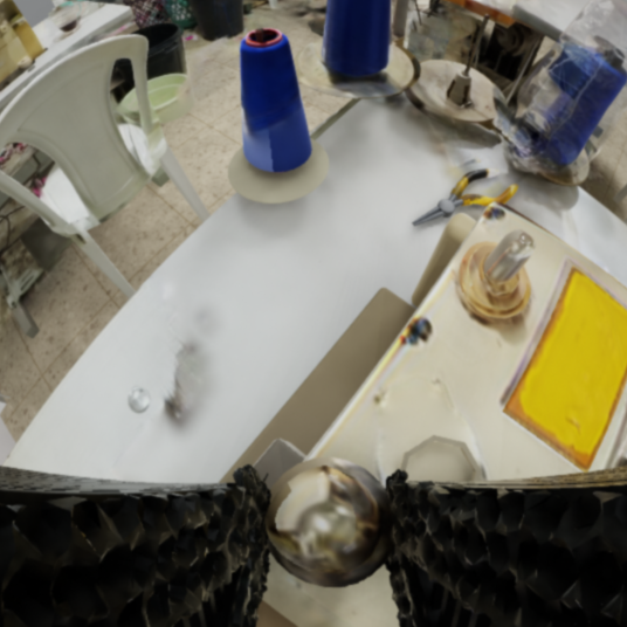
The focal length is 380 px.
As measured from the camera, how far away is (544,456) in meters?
0.09

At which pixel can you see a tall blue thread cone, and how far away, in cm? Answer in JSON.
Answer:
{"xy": [353, 18], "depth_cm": 27.9}

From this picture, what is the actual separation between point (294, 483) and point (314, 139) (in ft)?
1.30

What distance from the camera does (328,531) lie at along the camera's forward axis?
61 mm

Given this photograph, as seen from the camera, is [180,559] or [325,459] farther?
[325,459]

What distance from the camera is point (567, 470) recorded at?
8.4 centimetres

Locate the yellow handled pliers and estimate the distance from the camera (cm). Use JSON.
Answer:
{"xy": [447, 211], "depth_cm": 37.3}

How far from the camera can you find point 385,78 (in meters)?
0.35

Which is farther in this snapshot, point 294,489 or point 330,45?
point 330,45

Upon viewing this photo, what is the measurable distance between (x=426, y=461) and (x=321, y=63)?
1.391ft

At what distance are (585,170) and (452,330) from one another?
45.5 centimetres

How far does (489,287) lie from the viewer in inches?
3.96

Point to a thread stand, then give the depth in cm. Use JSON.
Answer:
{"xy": [457, 90], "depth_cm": 40.1}

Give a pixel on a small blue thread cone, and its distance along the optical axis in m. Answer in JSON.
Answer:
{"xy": [281, 131], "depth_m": 0.305}

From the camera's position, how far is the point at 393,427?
0.09 meters

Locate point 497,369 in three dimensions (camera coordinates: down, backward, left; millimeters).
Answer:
(15, -97, -52)

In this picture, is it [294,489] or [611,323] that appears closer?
[294,489]

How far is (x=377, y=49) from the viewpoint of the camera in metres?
0.31

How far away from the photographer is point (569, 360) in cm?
9.6

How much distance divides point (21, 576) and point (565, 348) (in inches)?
4.95

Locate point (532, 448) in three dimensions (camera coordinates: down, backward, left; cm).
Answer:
(3.7, -8.7, -6.1)
